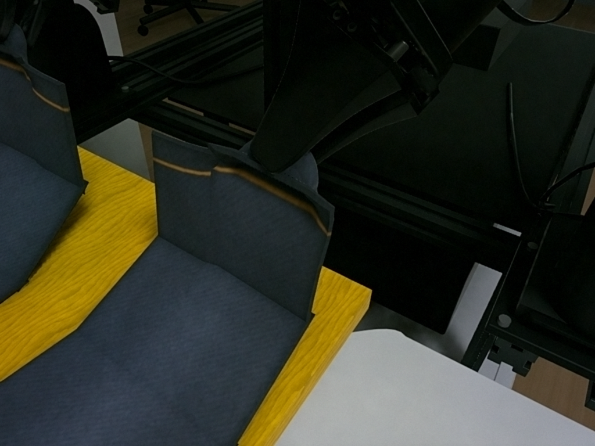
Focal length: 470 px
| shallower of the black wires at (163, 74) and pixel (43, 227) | pixel (43, 227) |
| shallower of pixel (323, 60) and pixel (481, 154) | pixel (323, 60) |
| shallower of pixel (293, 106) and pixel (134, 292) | pixel (293, 106) |
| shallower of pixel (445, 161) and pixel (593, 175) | pixel (445, 161) |
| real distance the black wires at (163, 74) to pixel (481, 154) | 441 mm |
